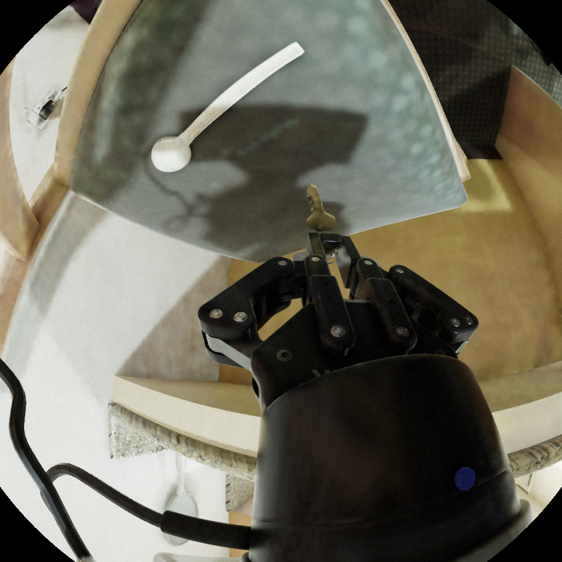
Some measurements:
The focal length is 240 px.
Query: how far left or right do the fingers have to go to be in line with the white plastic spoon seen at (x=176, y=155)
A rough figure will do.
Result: left: 5 inches
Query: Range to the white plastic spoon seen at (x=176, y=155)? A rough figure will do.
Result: about 7 inches
